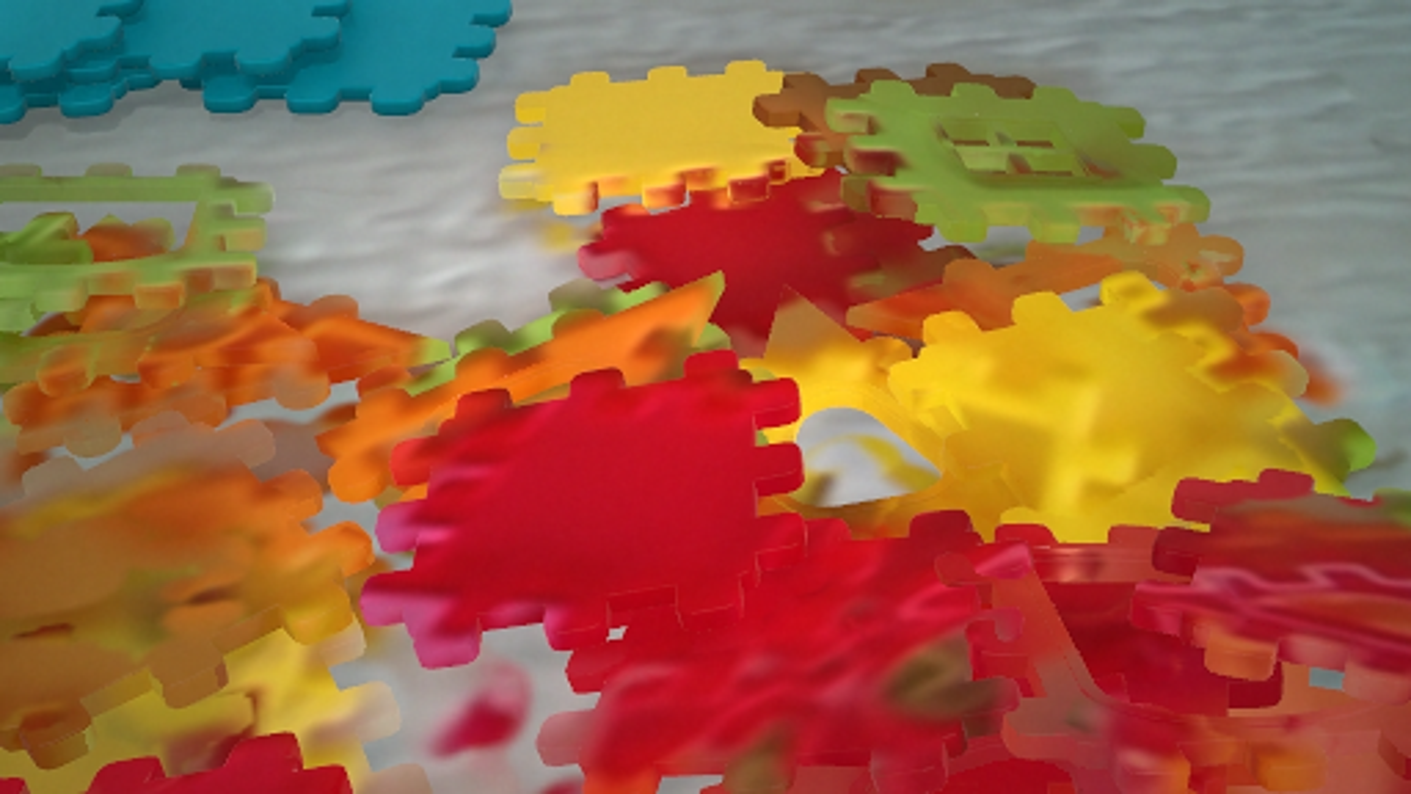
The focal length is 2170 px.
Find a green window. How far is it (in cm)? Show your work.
Position in the image: (1109, 188)
Endpoints: (843, 158), (1176, 169)
Span in the image = √((1176 - 843)² + (169 - 158)²) = 333 px
Physical span ≈ 5.4 cm
Distance = focal length × physical span / span in the image = 2170 × 5.4 / 333 = 35.2 cm
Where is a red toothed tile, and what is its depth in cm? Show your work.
Position in the image: (662, 511)
Endpoints: (377, 538), (804, 476)
Span in the image = √((804 - 377)² + (538 - 476)²) = 431 px
Physical span ≈ 5.3 cm
Distance = focal length × physical span / span in the image = 2170 × 5.3 / 431 = 26.7 cm
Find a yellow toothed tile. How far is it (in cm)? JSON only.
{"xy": [695, 117], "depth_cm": 36.8}
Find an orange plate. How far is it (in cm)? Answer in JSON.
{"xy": [188, 577], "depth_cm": 26.7}
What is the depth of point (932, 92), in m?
0.369
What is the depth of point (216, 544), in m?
0.273
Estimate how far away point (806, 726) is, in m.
0.226
